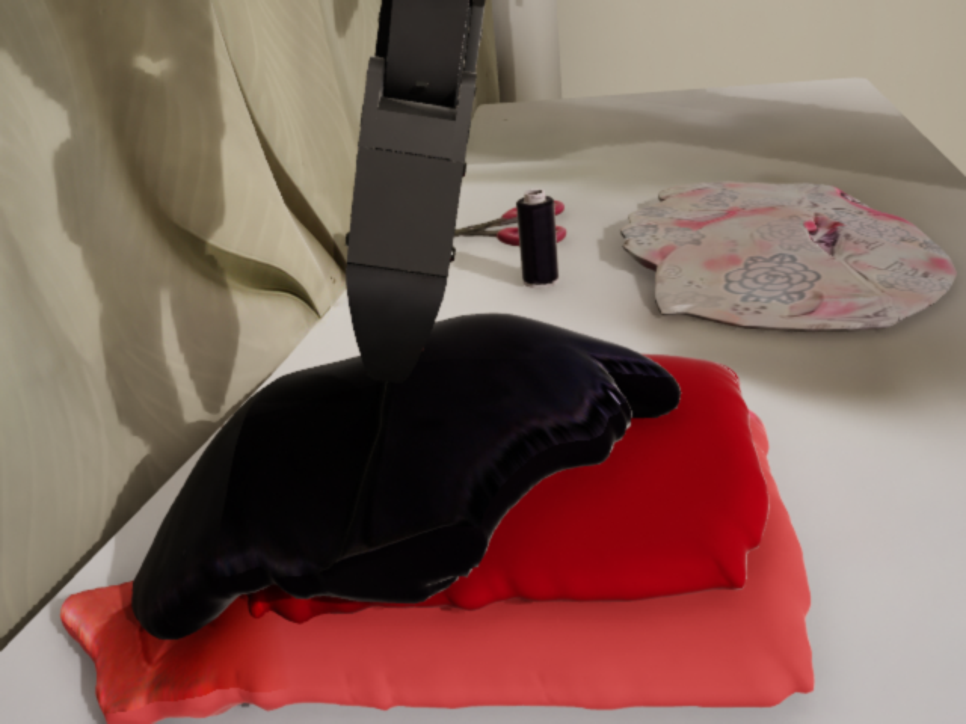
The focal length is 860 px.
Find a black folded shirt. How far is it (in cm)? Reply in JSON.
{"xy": [399, 524], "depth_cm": 23.8}
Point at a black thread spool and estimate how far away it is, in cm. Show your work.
Location: (545, 276)
Edge pixels: (534, 188), (540, 287)
Apparent span = √((540 - 534)² + (287 - 188)²) = 99 px
True span ≈ 6.1 cm
Distance = focal length · true span / apparent span = 860 · 6.1 / 99 = 53.0 cm
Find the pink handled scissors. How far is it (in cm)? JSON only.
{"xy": [510, 239], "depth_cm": 61.6}
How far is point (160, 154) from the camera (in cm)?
45.0
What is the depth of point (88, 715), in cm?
27.3
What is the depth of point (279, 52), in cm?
55.3
